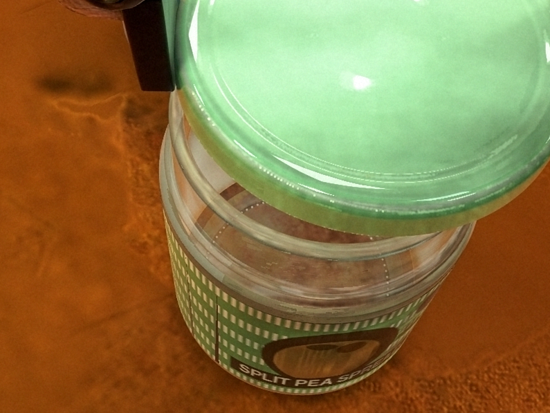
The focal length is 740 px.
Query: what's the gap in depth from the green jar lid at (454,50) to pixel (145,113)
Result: About 14.8 centimeters
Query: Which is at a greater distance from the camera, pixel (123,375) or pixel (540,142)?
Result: Pixel (123,375)
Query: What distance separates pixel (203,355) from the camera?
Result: About 25.5 centimeters
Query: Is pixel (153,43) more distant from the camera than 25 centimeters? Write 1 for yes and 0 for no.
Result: 0
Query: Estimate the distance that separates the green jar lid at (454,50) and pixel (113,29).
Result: About 20.6 centimeters
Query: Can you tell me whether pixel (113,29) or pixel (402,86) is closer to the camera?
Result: Pixel (402,86)
